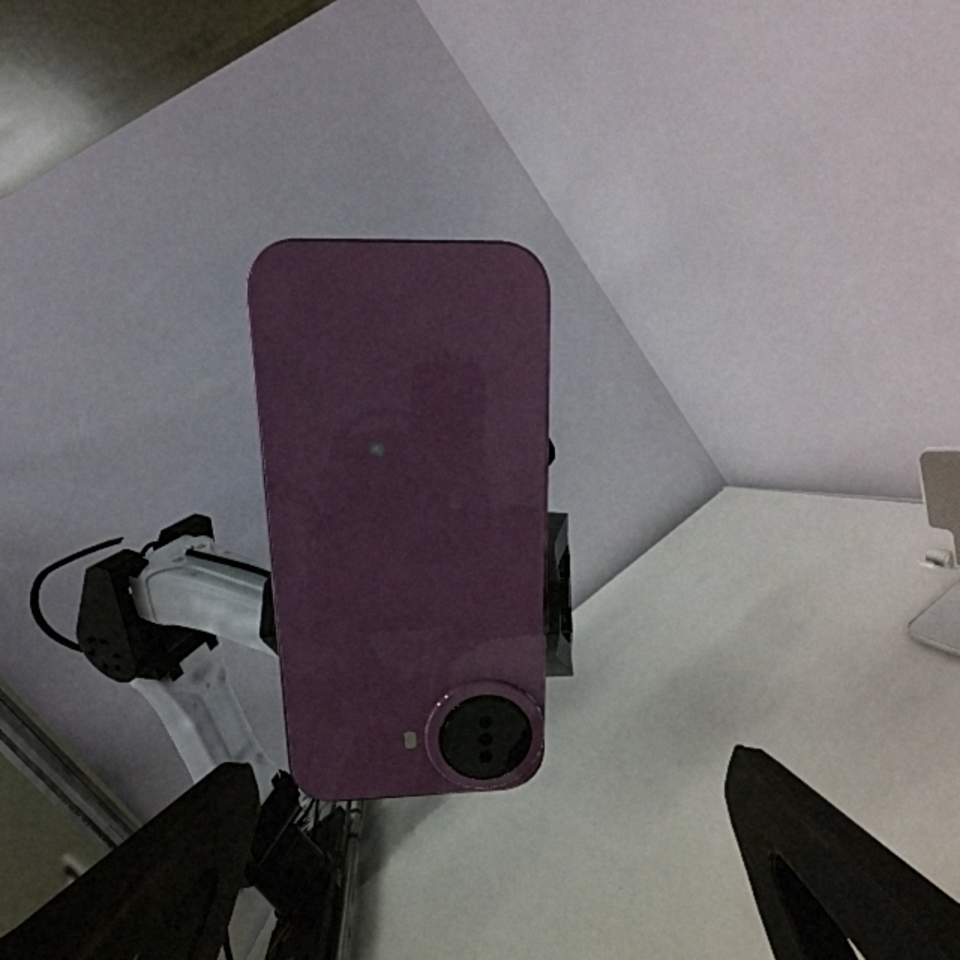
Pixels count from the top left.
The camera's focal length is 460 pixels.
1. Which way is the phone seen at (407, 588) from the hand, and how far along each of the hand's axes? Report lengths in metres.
0.021 m left; 0.018 m up; 0.039 m forward.
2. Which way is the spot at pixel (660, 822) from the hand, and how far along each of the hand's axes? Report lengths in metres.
0.143 m right; 0.302 m down; 0.191 m forward.
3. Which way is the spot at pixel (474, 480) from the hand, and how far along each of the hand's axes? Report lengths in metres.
0.003 m left; 0.046 m up; 0.045 m forward.
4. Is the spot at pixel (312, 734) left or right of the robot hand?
Left.
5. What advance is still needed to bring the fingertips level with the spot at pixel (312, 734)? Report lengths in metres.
0.029 m.
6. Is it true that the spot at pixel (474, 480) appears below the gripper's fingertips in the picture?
No.
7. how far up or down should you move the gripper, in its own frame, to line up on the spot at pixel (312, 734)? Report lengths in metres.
0.021 m down.
